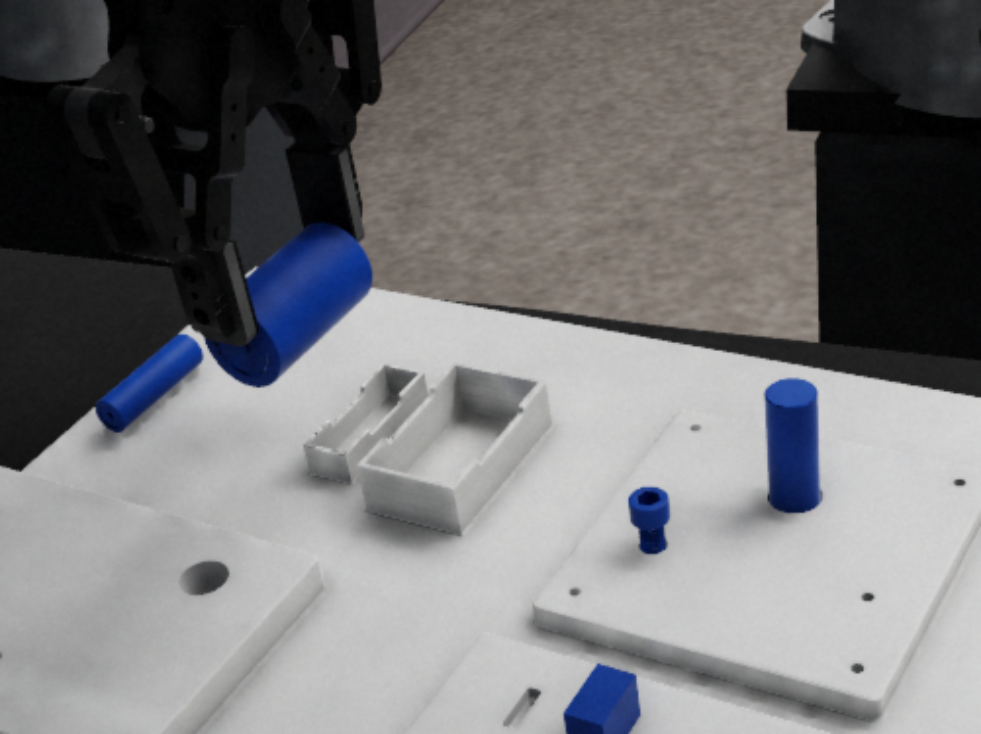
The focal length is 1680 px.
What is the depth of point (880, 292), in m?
0.792
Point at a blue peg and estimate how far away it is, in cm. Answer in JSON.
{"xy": [784, 421], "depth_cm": 51.3}
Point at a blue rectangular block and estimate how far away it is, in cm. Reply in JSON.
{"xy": [594, 707], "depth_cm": 45.8}
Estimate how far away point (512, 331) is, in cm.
66.0
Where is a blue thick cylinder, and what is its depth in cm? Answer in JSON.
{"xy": [333, 276], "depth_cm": 58.4}
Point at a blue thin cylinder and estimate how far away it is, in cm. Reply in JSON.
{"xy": [134, 402], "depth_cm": 64.6}
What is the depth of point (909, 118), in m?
0.743
